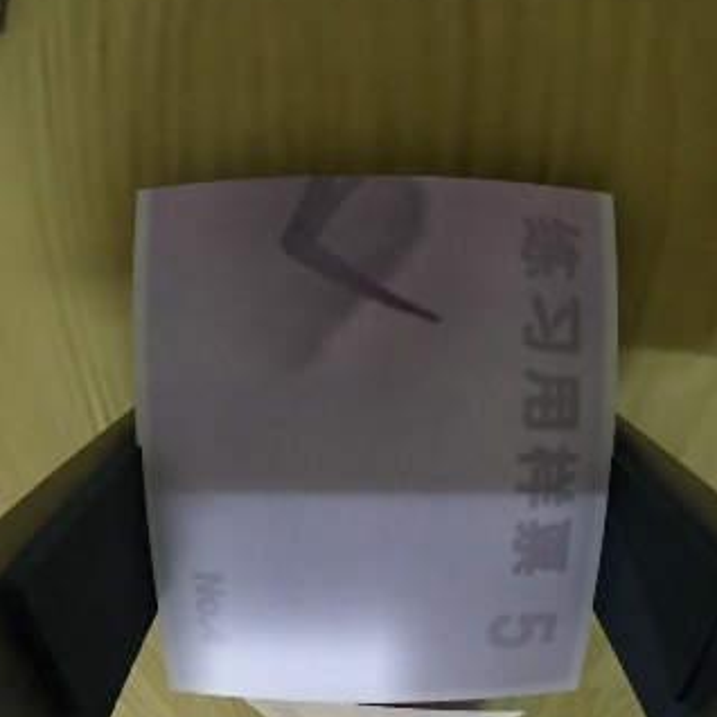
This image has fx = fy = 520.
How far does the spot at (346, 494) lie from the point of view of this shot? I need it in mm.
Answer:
about 59 millimetres
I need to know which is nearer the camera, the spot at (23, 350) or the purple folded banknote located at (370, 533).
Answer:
the purple folded banknote located at (370, 533)
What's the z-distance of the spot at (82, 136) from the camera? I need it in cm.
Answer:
about 8.4 centimetres
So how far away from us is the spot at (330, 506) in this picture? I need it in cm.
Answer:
about 5.9 centimetres
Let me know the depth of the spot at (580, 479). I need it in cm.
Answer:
about 5.8 centimetres
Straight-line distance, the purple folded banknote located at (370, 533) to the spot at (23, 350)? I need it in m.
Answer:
about 0.094 metres
